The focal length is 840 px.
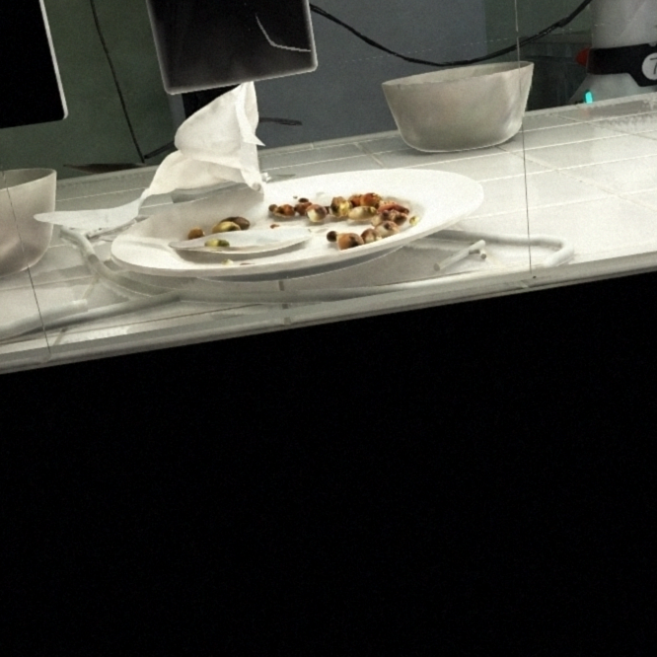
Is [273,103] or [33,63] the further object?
[273,103]

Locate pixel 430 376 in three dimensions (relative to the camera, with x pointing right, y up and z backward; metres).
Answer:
(0.050, -0.023, -0.412)

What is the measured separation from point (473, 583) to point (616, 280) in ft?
0.582

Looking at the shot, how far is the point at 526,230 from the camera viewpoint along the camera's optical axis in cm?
48.6

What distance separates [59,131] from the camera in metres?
2.880

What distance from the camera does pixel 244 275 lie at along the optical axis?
16.59 inches

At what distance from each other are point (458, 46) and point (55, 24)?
4.565ft

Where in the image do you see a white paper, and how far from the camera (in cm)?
(222, 127), 47.5 cm

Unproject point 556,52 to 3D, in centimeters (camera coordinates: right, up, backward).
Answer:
(70.0, 84.5, -257.5)

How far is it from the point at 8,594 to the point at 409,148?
58.3 cm

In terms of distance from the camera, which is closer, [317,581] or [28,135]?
[317,581]

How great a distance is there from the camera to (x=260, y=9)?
0.344 meters

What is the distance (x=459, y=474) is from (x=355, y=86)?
1.912 metres

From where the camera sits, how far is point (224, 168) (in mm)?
544

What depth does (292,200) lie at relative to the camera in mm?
555

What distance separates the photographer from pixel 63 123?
2.873m

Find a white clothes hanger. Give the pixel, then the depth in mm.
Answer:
(33, 327), 393 mm

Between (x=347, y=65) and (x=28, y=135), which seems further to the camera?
(x=28, y=135)

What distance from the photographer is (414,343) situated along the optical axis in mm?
405

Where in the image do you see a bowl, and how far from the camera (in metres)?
[457, 104], 0.751 metres
